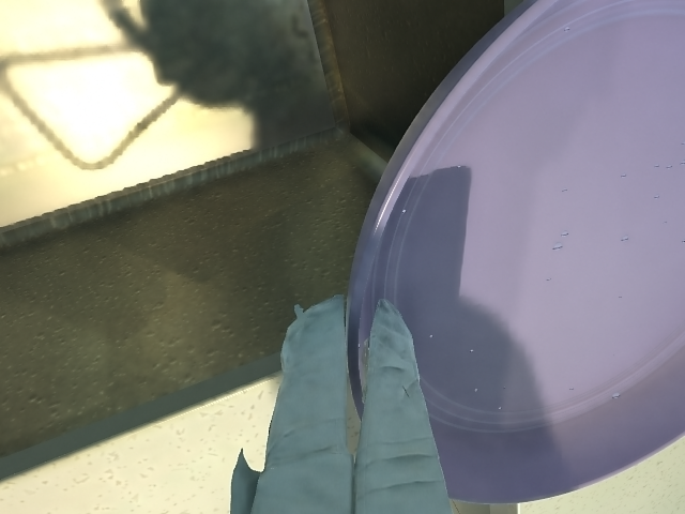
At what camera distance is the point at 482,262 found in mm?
163

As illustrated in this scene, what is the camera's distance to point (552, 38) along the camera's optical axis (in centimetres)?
13.1

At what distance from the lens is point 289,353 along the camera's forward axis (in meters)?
0.11

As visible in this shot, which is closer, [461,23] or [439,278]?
[439,278]

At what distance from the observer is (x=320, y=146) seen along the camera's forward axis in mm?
372

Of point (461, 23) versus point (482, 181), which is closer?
point (482, 181)

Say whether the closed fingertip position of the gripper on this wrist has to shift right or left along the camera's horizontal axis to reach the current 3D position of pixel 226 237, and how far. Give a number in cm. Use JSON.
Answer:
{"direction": "left", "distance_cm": 7.2}

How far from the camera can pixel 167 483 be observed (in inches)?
8.18

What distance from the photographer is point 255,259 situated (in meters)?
0.27

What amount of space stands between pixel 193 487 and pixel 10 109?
253 millimetres

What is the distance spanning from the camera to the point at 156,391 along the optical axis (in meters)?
0.21

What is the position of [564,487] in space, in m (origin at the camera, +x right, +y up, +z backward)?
(0.090, -0.094, -0.202)

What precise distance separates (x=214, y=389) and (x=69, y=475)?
0.06 metres

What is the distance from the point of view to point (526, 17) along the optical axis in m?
0.10

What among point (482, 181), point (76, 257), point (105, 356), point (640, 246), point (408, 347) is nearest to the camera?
point (408, 347)

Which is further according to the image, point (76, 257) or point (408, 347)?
point (76, 257)

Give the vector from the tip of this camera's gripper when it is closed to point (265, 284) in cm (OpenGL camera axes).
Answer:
(-4.1, 0.2, -11.3)

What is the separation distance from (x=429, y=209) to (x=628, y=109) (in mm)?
69

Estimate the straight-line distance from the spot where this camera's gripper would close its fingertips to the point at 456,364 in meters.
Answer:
0.06

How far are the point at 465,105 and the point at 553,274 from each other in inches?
3.00

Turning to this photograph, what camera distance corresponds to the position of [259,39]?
12.97 inches

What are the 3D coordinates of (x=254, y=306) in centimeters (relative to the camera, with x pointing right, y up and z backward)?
(-4.2, -2.4, -23.7)

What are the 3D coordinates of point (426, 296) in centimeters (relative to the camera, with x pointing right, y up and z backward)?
(2.7, -1.3, -16.2)

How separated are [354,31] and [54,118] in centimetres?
19.7

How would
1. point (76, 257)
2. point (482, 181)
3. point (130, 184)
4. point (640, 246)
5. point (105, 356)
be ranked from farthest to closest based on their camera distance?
point (130, 184) → point (76, 257) → point (105, 356) → point (640, 246) → point (482, 181)

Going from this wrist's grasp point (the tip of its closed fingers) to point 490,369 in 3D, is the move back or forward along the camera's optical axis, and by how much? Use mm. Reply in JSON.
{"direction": "forward", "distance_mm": 53}

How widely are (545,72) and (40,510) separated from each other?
23.6cm
